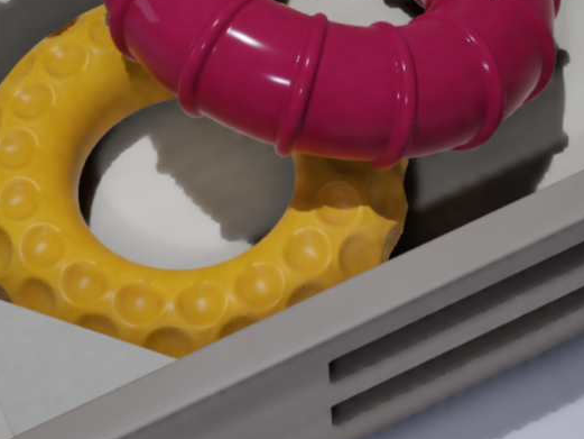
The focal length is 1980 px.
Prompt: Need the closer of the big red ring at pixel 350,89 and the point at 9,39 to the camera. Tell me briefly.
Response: The big red ring at pixel 350,89, by the look of it.

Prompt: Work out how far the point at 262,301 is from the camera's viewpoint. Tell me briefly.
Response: About 37 cm from the camera.

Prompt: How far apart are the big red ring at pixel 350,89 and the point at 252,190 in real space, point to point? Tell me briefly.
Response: Around 5 cm, point to point.

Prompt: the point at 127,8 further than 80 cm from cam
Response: No.

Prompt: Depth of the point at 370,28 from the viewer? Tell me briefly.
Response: 37 cm.

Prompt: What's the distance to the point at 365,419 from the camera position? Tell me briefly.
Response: That's 37 cm.

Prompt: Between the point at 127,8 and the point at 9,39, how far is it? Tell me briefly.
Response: Around 6 cm, point to point.

